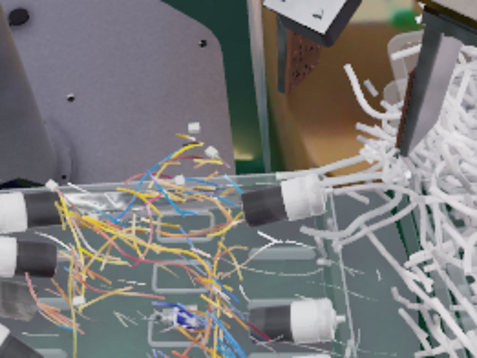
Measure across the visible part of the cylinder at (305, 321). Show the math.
Actual size: about 5.6 cm
Edges: (256, 327), (345, 317)
Size in pixels = sqrt((345 - 256)^2 + (327 - 317)^2) = 90 px
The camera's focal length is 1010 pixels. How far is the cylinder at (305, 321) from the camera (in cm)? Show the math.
Distance from the camera = focal length * actual size / size in pixels = 1010 * 5.6 / 90 = 62.8 cm
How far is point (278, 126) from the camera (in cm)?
119.9
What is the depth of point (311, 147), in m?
1.236
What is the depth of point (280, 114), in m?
1.179
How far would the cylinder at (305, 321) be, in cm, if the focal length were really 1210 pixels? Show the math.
Distance from the camera = focal length * actual size / size in pixels = 1210 * 5.6 / 90 = 75.3 cm
